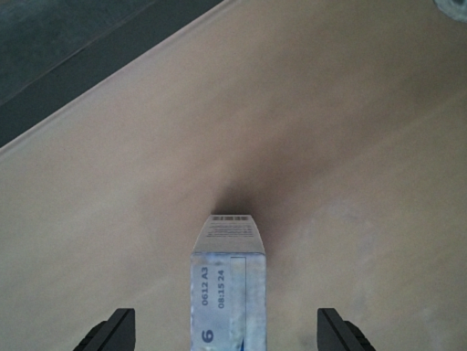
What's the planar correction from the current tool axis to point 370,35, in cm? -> Right: 12 cm, up: 19 cm.
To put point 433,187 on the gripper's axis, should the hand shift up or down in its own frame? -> Up.
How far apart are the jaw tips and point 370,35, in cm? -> Approx. 25 cm.
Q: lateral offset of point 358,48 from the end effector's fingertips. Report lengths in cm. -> Right: 11 cm.
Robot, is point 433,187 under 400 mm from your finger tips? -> Yes.
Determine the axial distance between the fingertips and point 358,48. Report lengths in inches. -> Approx. 4 in.
